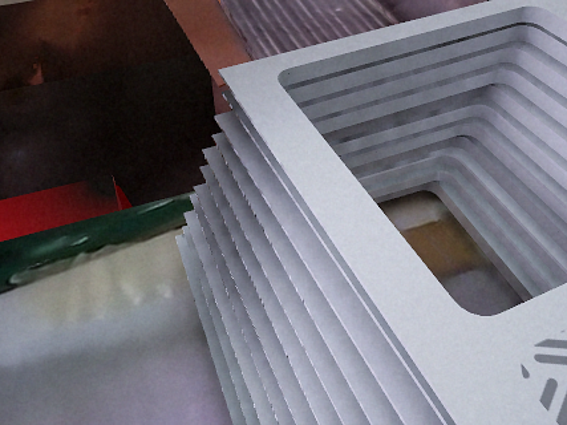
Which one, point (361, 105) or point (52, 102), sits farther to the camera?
point (52, 102)

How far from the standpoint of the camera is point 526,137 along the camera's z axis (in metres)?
0.292

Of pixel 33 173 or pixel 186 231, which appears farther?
pixel 33 173

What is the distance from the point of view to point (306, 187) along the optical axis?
0.607 feet

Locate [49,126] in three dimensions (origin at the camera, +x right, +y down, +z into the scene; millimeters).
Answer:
(-765, -280, 1662)

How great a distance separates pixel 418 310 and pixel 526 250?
0.175 meters

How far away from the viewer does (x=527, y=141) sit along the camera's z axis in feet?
0.958

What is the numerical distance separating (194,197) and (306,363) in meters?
0.129

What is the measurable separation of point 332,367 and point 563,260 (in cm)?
16.2

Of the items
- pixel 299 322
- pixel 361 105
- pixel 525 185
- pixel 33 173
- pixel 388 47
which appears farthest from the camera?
pixel 33 173

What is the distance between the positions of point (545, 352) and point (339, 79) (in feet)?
0.524

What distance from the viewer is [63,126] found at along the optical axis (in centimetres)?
166.2

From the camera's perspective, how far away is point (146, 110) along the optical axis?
1.717 metres

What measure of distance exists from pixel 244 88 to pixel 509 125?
0.167 metres

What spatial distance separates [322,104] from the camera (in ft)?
0.850

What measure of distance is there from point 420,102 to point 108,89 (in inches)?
67.19

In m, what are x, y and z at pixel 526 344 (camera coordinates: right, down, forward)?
(0.068, 0.037, 0.144)

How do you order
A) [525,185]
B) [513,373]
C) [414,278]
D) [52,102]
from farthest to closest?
[52,102]
[525,185]
[414,278]
[513,373]

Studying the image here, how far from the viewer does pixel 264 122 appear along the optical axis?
0.690 feet

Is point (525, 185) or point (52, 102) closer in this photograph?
point (525, 185)

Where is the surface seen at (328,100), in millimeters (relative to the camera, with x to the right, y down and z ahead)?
(23, -57, 259)

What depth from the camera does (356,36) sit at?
0.841 feet

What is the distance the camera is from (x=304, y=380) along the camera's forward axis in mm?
196
